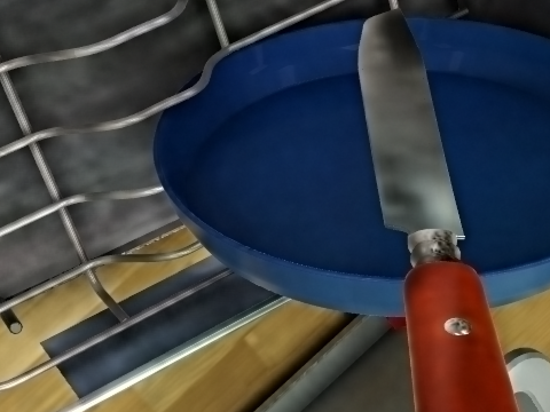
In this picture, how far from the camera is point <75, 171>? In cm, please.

46.5 centimeters or so.

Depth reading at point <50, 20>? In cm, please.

Close to 44.3 centimeters.

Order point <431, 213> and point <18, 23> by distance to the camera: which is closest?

The nearer one is point <431, 213>.

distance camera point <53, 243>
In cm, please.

Close to 47.0 centimeters.

